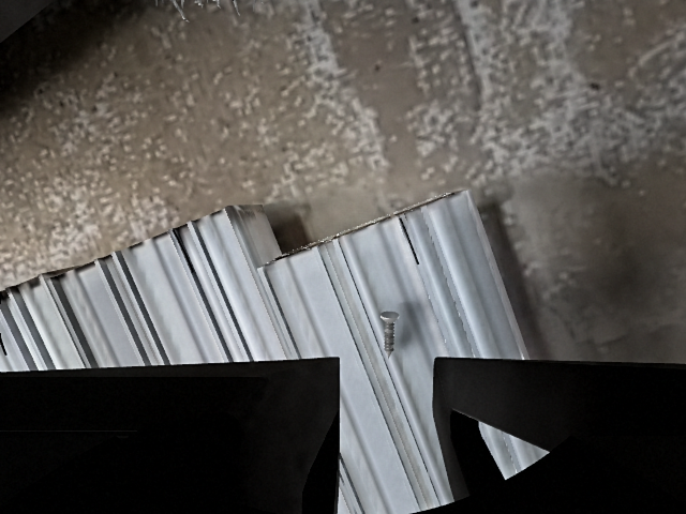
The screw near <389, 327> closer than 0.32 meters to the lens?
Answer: yes
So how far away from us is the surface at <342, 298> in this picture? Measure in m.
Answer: 0.163 meters
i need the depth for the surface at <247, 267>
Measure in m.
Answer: 0.165 meters
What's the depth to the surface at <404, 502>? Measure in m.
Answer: 0.173 meters
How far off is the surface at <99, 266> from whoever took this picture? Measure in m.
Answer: 0.168 meters
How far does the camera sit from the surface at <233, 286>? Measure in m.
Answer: 0.167 meters
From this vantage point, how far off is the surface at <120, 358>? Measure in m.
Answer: 0.177 meters
